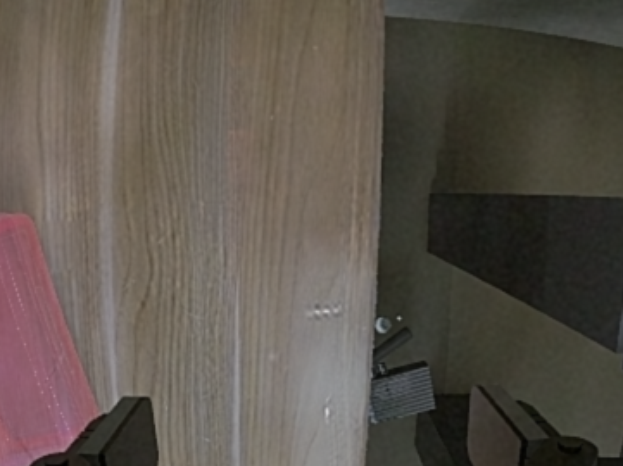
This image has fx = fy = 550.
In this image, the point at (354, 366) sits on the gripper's right.
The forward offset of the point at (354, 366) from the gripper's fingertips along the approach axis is 29 centimetres.
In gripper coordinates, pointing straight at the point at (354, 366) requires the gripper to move down.
